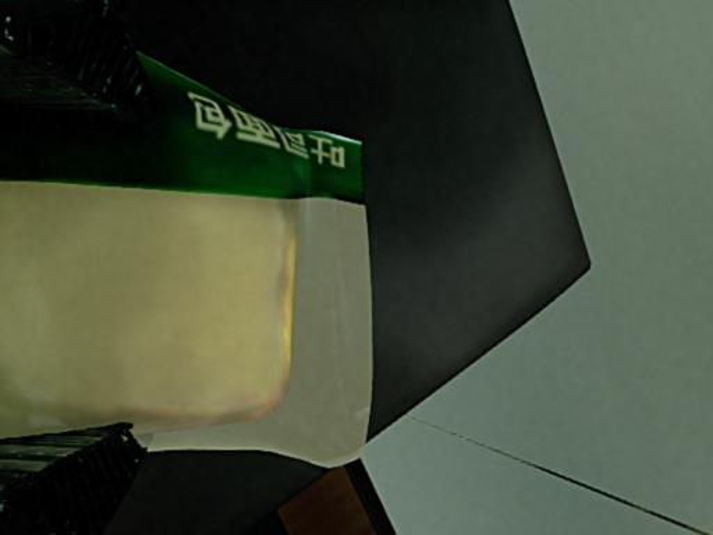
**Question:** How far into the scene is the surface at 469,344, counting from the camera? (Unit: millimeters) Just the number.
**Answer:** 402

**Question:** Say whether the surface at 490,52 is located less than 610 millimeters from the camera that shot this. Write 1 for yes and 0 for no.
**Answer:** 1

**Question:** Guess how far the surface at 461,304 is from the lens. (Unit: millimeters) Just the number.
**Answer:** 399

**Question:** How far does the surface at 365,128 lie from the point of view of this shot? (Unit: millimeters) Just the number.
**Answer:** 368

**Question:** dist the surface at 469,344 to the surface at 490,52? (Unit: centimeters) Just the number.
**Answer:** 18.3

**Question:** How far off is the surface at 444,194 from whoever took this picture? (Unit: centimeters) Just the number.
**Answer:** 39.3

